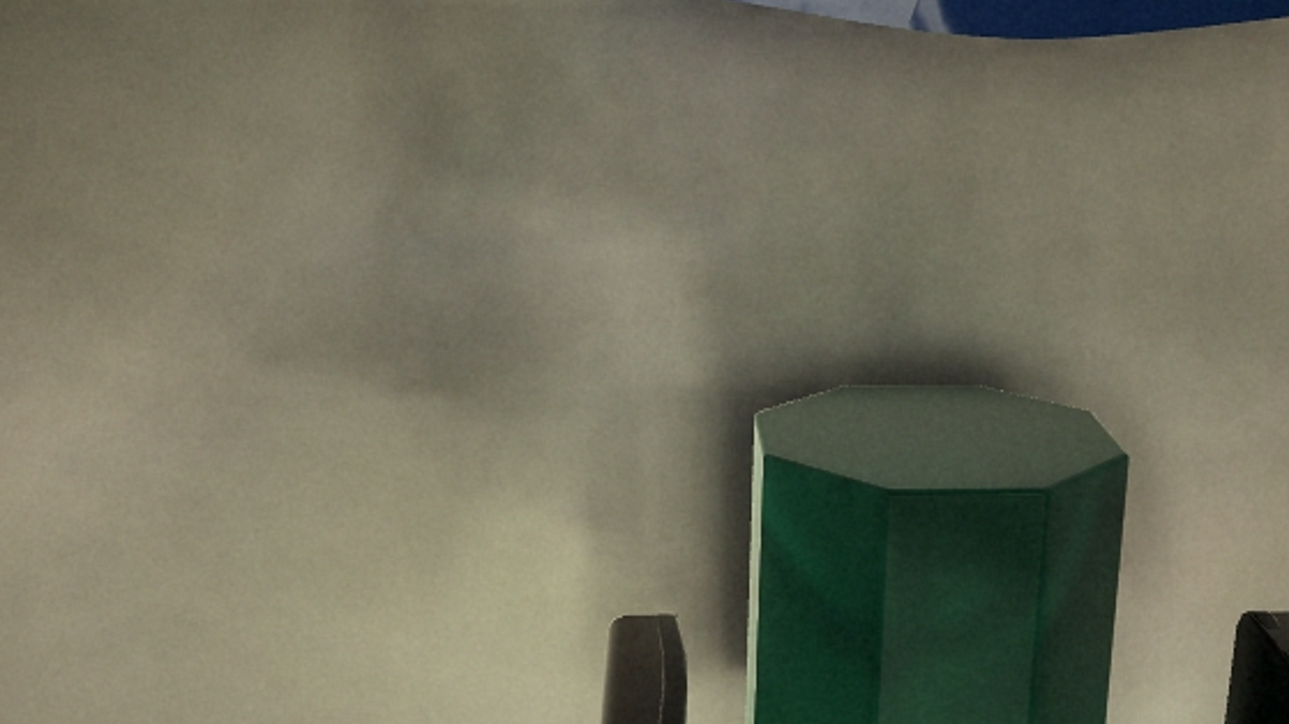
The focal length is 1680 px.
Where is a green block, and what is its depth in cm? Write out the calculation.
Location: (953, 616)
Endpoints: (749, 599), (1115, 610)
Size in pixels = sqrt((1115 - 749)^2 + (610 - 599)^2) = 366 px
True size ≈ 3.7 cm
Depth = focal length * true size / size in pixels = 1680 * 3.7 / 366 = 17.0 cm
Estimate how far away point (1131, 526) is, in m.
0.199
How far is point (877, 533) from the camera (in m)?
0.159
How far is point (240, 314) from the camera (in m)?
0.189
